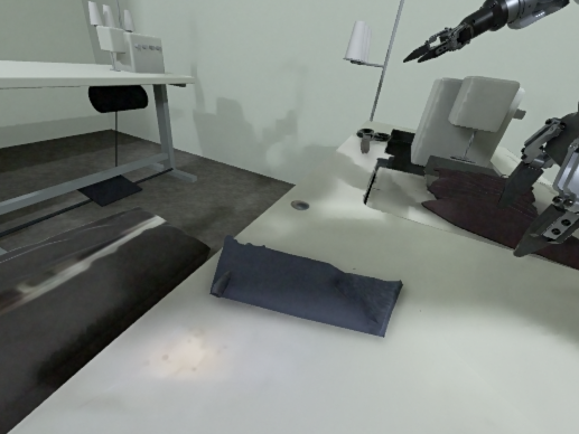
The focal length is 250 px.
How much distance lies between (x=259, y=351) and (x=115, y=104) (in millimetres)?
1870

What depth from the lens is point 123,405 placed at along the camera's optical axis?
15.3 centimetres

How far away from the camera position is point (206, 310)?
0.672 ft

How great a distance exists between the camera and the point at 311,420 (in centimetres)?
15.5

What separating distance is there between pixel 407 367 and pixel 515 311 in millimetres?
140

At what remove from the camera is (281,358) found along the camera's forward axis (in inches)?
7.14

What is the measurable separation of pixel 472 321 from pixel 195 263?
3.369 ft

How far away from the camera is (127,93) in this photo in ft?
5.067

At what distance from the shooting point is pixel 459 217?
369 mm

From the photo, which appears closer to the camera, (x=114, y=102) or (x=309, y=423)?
(x=309, y=423)

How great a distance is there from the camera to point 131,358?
172 millimetres

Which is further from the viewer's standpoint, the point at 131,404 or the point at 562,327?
the point at 562,327

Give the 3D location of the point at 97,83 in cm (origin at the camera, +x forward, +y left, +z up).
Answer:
(109.5, 86.1, 62.3)

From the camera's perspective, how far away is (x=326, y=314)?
0.668 feet

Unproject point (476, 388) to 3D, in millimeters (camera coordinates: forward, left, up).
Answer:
(178, -128, -113)

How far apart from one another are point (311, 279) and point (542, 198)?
1.820ft

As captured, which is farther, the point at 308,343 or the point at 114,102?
the point at 114,102

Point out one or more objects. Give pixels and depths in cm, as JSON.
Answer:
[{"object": "grey blue fabric scrap", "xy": [352, 311], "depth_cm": 21.0}]
